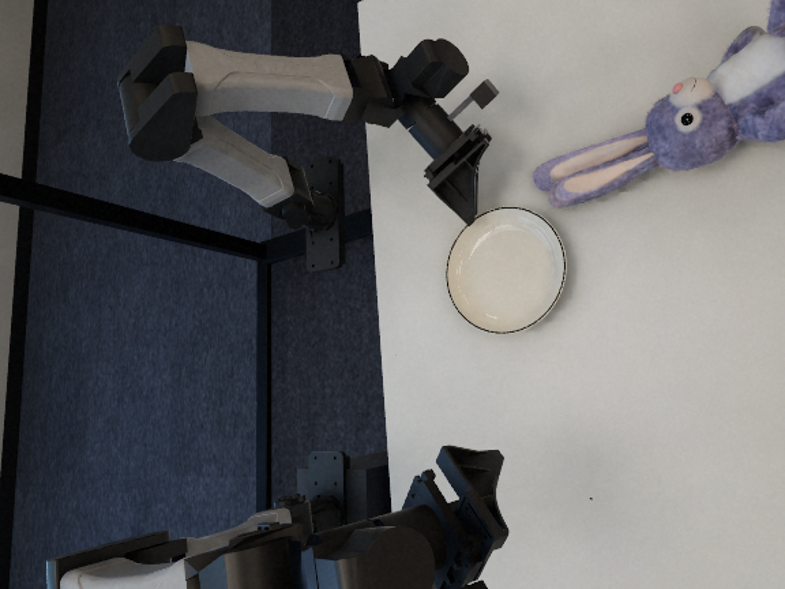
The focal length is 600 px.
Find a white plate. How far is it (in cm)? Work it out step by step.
Pixel: (503, 251)
Opposite edges: (460, 316), (551, 225)
Size in pixels = √((551 - 460)² + (316 - 225)²) = 129 px
True size ≈ 18.5 cm
Depth = focal length · true size / size in pixels = 600 · 18.5 / 129 = 86.0 cm
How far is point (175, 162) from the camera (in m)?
2.433
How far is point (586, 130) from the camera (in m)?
0.854
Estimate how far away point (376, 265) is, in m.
0.987
